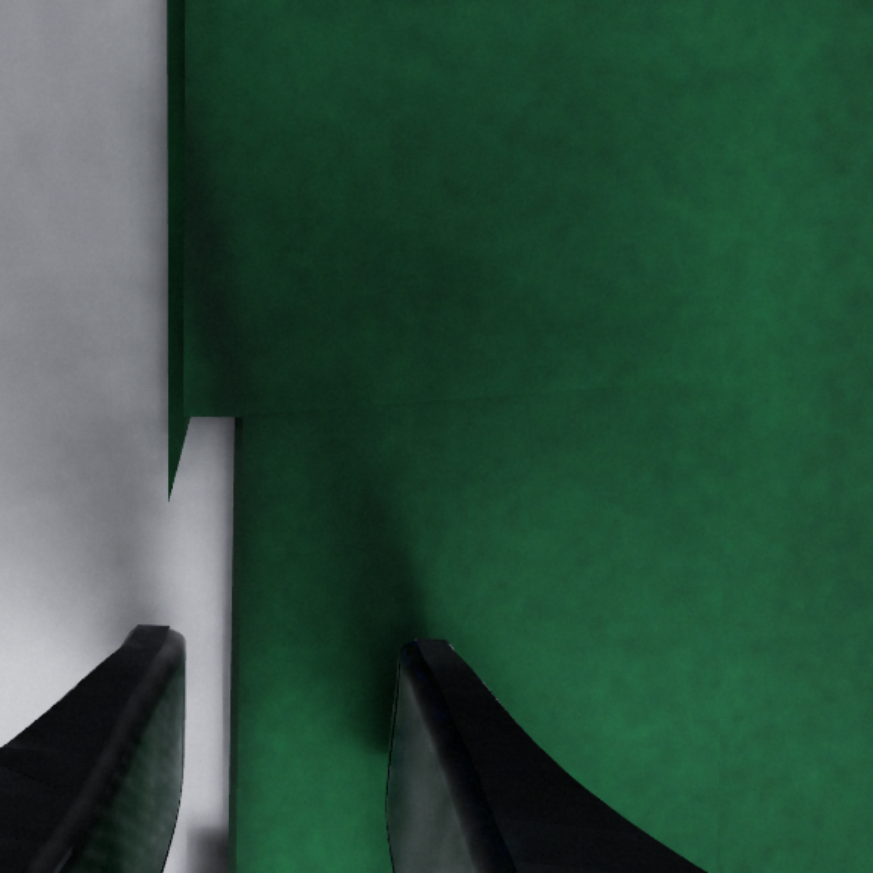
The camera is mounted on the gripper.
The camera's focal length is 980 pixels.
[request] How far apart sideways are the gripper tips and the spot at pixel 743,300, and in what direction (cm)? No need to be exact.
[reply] 6 centimeters right
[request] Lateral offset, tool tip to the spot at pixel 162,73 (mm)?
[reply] 17 millimeters left
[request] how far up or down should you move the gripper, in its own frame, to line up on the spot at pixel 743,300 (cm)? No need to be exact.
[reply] 5 centimeters up
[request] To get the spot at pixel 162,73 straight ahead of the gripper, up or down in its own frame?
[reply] up
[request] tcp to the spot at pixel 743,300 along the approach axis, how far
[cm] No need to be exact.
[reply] 2 centimeters
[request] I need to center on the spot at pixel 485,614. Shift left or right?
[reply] right
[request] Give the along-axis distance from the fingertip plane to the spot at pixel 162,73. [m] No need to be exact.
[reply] 0.03 meters
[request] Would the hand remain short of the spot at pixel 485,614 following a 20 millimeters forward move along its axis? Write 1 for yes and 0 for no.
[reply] 0
